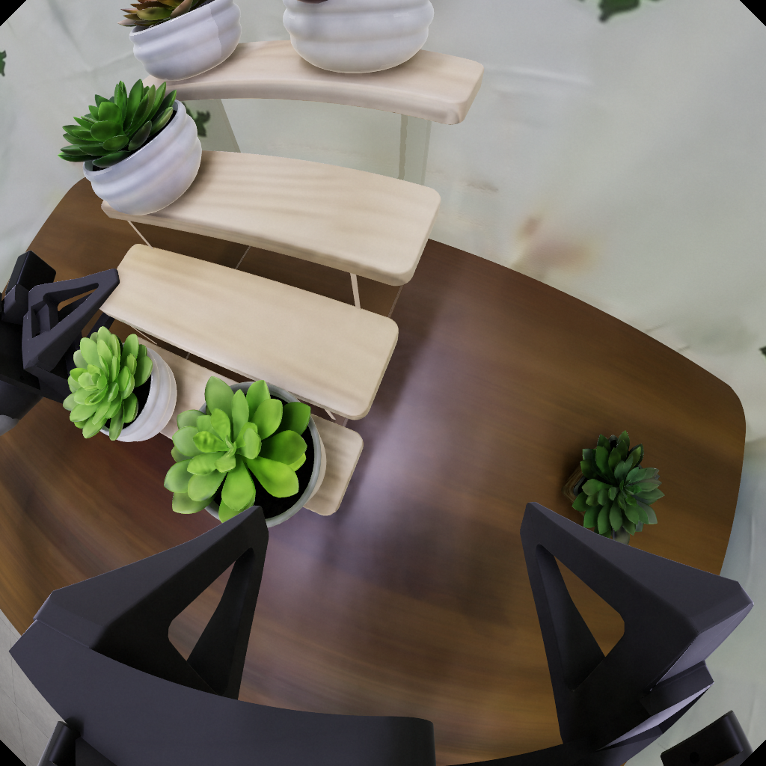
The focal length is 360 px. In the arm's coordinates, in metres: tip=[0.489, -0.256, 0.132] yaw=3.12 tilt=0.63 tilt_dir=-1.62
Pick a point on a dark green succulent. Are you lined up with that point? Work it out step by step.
Dark green succulent: pixel (600, 488)
Spot straight below the gripper: (389, 500)
Error right in the picture ≈ 0.141 m
Error up in the picture ≈ 0.000 m
Picture right, in the arm's axes = (cos(yaw), sin(yaw)) = (cos(3.12), sin(3.12)) = (-1.000, 0.022)
Picture up, in the arm's axes = (-sin(yaw), cos(yaw)) = (-0.022, -1.000)
Move = error right × picture right + error up × picture up = 0.141 × (-1.000, 0.022) + 0.000 × (-0.022, -1.000) = (-0.141, 0.003) m
New position = tip + move = (0.489, -0.256) + (-0.141, 0.003) = (0.348, -0.253) m
Distance to move = √((-0.141)² + 0.003²) = 0.141 m
Lined up (within 0.02 m)? 0.141 ≥ 0.02, so no
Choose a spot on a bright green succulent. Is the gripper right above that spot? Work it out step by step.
Bright green succulent: pixel (279, 431)
Spot straight below the gripper: (389, 500)
Error right in the picture ≈ -0.049 m
Error up in the picture ≈ 0.036 m
Picture right, in the arm's axes = (cos(yaw), sin(yaw)) = (cos(3.12), sin(3.12)) = (-1.000, 0.022)
Picture up, in the arm's axes = (-sin(yaw), cos(yaw)) = (-0.022, -1.000)
Move = error right × picture right + error up × picture up = -0.049 × (-1.000, 0.022) + 0.036 × (-0.022, -1.000) = (0.048, -0.037) m
New position = tip + move = (0.489, -0.256) + (0.048, -0.037) = (0.537, -0.293) m
Distance to move = √(0.048² + (-0.037)²) = 0.061 m
Lined up (within 0.02 m)? 0.061 ≥ 0.02, so no
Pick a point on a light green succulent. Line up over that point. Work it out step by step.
Light green succulent: pixel (141, 396)
Spot straight below the gripper: (389, 500)
Error right in the picture ≈ -0.147 m
Error up in the picture ≈ 0.058 m
Picture right, in the arm's axes = (cos(yaw), sin(yaw)) = (cos(3.12), sin(3.12)) = (-1.000, 0.022)
Picture up, in the arm's axes = (-sin(yaw), cos(yaw)) = (-0.022, -1.000)
Move = error right × picture right + error up × picture up = -0.147 × (-1.000, 0.022) + 0.058 × (-0.022, -1.000) = (0.146, -0.061) m
New position = tip + move = (0.489, -0.256) + (0.146, -0.061) = (0.635, -0.317) m
Distance to move = √(0.146² + (-0.061)²) = 0.158 m
Lined up before the move (within 0.02 m)? 0.158 ≥ 0.02, so no
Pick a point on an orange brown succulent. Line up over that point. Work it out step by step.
Orange brown succulent: pixel (199, 25)
Spot straight below the gripper: (389, 500)
Error right in the picture ≈ -0.087 m
Error up in the picture ≈ 0.201 m
Picture right, in the arm's axes = (cos(yaw), sin(yaw)) = (cos(3.12), sin(3.12)) = (-1.000, 0.022)
Picture up, in the arm's axes = (-sin(yaw), cos(yaw)) = (-0.022, -1.000)
Move = error right × picture right + error up × picture up = -0.087 × (-1.000, 0.022) + 0.201 × (-0.022, -1.000) = (0.083, -0.203) m
New position = tip + move = (0.489, -0.256) + (0.083, -0.203) = (0.572, -0.459) m
Distance to move = √(0.083² + (-0.203)²) = 0.219 m
Lined up before the move (within 0.02 m)? 0.219 ≥ 0.02, so no
